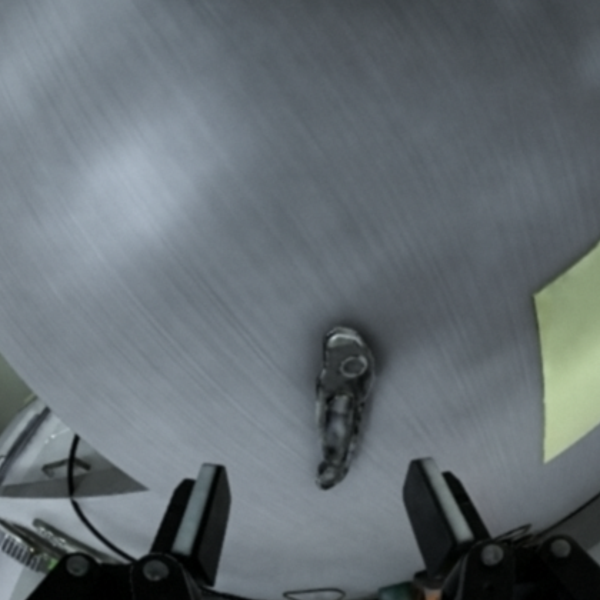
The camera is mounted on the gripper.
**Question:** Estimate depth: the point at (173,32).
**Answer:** 2.9 inches

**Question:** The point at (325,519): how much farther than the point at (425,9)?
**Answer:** 6.0 inches

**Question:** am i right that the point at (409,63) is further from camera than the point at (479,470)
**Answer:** no

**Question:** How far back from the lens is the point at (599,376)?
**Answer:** 6.1 inches

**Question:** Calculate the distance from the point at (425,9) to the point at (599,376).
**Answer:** 9.9 inches

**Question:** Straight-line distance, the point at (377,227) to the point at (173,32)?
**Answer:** 4.0 inches

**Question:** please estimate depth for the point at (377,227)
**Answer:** 4.3 inches

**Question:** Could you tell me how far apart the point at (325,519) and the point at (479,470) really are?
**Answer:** 5.0 inches

